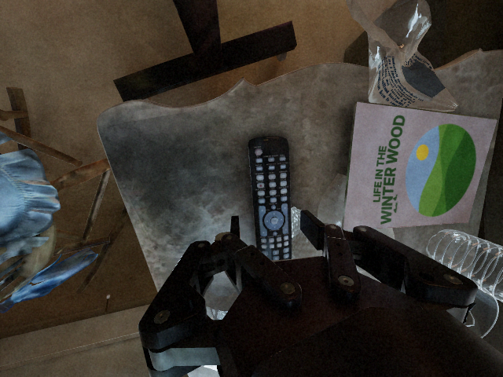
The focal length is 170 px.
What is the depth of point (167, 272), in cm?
23.9
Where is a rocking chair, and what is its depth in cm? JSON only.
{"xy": [27, 272], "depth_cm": 37.3}
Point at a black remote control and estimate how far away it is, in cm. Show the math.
Position in the image: (273, 231)
Edges: (252, 199), (290, 196)
Apparent span = √((290 - 252)² + (199 - 196)²) = 38 px
Actual span ≈ 4.9 cm
Distance from the camera = focal length × actual span / apparent span = 170 × 4.9 / 38 = 21.9 cm
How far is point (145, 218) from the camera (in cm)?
21.8
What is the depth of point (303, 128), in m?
0.21
